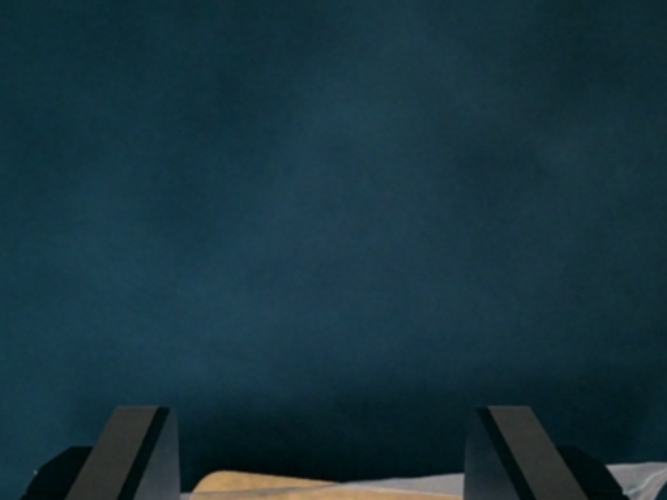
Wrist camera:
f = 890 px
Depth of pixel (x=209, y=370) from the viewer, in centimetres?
Looks like 17.6 cm.

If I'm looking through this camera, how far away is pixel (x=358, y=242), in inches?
6.5 in.

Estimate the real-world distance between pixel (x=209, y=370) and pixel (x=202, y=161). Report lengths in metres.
I get 0.043 m.

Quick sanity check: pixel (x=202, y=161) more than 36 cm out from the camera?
No

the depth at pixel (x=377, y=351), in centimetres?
Roughly 17.5 cm.

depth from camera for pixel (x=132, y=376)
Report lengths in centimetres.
17.6 cm.

